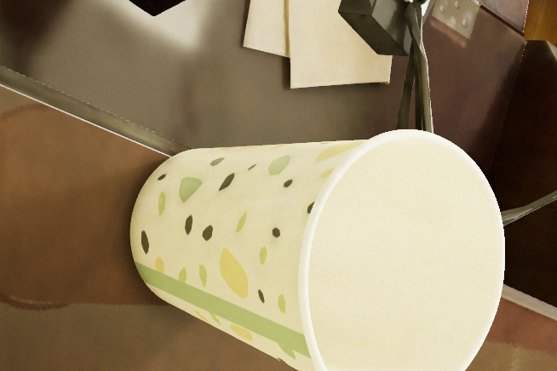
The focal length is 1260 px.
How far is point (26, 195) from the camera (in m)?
0.414
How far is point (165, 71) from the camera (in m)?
0.747
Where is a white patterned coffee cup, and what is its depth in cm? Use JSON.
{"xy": [323, 286], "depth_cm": 46.0}
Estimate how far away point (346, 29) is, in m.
0.832
